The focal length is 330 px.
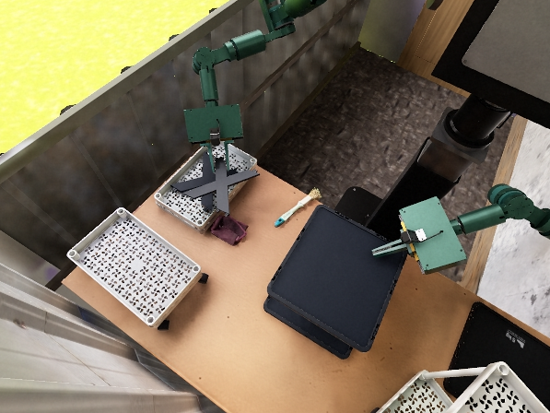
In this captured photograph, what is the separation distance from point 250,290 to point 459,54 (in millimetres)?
747

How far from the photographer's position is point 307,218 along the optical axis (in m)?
1.009

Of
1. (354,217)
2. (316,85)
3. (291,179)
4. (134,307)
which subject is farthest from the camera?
(316,85)

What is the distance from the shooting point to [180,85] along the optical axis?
1.160 m

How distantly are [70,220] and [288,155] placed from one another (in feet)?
4.667

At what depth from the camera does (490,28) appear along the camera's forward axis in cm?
62.1

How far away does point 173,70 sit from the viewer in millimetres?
1064

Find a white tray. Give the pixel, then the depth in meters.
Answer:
(172, 208), 0.925 meters

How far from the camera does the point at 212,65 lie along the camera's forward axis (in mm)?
915

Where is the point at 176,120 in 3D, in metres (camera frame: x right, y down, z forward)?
(-0.365, -0.320, 1.215)

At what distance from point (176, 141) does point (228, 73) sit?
357 millimetres

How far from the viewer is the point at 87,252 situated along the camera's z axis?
0.869 metres

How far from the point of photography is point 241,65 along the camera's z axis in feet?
4.618

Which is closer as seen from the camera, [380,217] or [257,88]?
[380,217]

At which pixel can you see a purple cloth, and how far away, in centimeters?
(229, 230), 95.4 centimeters

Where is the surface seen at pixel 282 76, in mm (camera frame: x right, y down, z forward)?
(43, -736, 1835)

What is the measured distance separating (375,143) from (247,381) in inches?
75.87

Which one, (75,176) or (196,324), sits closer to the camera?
(196,324)

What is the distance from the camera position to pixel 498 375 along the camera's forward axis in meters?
0.560
